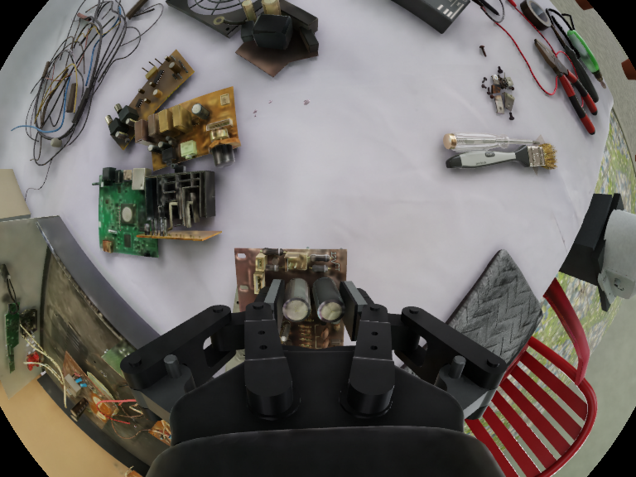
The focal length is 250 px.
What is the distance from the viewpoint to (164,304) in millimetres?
244

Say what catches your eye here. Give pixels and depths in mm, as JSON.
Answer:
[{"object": "paintbrush", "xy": [530, 155], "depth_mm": 210}, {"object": "orange circuit board", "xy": [193, 137], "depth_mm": 212}, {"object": "electronic component", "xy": [193, 197], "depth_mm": 209}, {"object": "red plastic chair", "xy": [566, 317], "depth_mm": 334}]

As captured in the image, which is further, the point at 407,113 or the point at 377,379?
the point at 407,113

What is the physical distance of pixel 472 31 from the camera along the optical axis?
195 millimetres

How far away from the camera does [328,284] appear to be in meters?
0.153

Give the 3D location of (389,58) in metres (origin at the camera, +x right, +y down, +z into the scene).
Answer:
(0.075, -0.189, 0.205)

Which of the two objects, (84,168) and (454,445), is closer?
(454,445)

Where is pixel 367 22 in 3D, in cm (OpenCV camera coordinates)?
(5.4, -23.8, 19.6)

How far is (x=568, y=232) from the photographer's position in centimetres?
24.1

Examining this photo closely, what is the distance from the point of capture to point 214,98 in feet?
0.676

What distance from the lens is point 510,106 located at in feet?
0.684

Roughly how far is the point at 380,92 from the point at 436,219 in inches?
5.54

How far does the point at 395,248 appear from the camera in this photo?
0.780ft

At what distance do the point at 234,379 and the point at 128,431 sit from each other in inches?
21.57

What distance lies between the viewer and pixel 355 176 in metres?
0.226

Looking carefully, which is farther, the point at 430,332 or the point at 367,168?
the point at 367,168

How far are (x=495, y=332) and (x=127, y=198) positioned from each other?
18.39 inches

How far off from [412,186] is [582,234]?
428 mm
